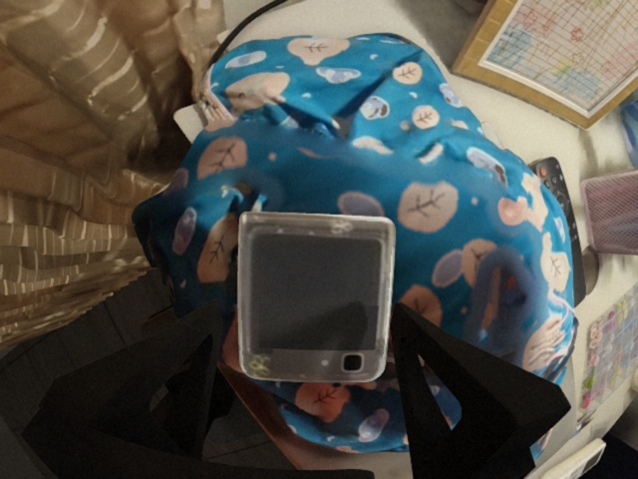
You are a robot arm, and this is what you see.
How far back from the lens is the clear button box seen at 616,363 in inches? Leave out the unit.
7.3
How far from the black cable seen at 255,14 is the spot at pixel 299,37 in inches? Leave out the unit.
2.0
So how far is the clear button box seen at 616,363 from the dark-screened rectangular gadget seen at 284,291 in inches? Leave out the unit.
15.8
Between the black cable seen at 255,14 and the spot at pixel 367,414, which is nearer the lens?
spot at pixel 367,414
